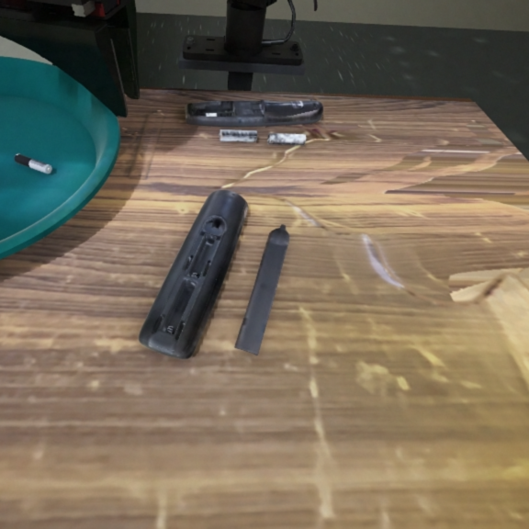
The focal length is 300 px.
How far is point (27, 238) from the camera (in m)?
0.256
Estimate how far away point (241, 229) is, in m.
0.314
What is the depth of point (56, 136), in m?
0.380
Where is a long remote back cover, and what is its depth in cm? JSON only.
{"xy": [245, 335], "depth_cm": 25.6}
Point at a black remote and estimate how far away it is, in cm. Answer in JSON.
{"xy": [183, 331], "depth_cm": 23.7}
